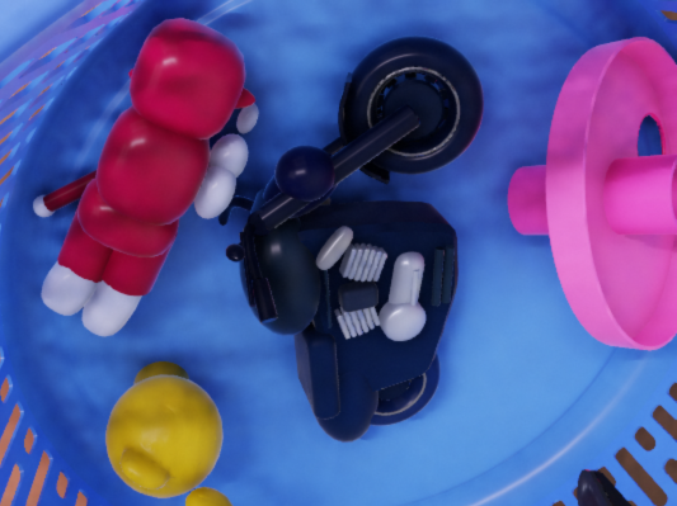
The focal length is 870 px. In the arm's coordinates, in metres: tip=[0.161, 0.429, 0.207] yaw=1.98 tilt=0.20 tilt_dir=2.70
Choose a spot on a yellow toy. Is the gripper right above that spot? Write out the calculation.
Yellow toy: pixel (177, 448)
Going straight down, the gripper lands at: (176, 72)
Gap right in the image ≈ -0.010 m
Gap up in the image ≈ -0.168 m
Image right, in the arm's axes = (cos(yaw), sin(yaw)) = (cos(1.98), sin(1.98)) = (-0.398, 0.917)
Image up, in the arm's axes = (-sin(yaw), cos(yaw)) = (-0.917, -0.398)
Move = gap right × image right + gap up × image up = -0.010 × (-0.398, 0.917) + (-0.168) × (-0.917, -0.398) = (0.158, 0.058) m
Goal = tip + move = (0.161, 0.429) + (0.158, 0.058) = (0.319, 0.487) m
Length of the move = √(0.158² + 0.058²) = 0.168 m
Lined up (within 0.02 m)? 0.168 ≥ 0.02, so no
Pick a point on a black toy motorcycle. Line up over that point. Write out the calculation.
Black toy motorcycle: pixel (371, 362)
Going straight down, the gripper lands at: (176, 72)
Gap right in the image ≈ 0.090 m
Gap up in the image ≈ -0.154 m
Image right, in the arm's axes = (cos(yaw), sin(yaw)) = (cos(1.98), sin(1.98)) = (-0.398, 0.917)
Image up, in the arm's axes = (-sin(yaw), cos(yaw)) = (-0.917, -0.398)
Move = gap right × image right + gap up × image up = 0.090 × (-0.398, 0.917) + (-0.154) × (-0.917, -0.398) = (0.105, 0.144) m
Goal = tip + move = (0.161, 0.429) + (0.105, 0.144) = (0.266, 0.573) m
Length of the move = √(0.105² + 0.144²) = 0.178 m
Already lined up (within 0.02 m)? 0.178 ≥ 0.02, so no
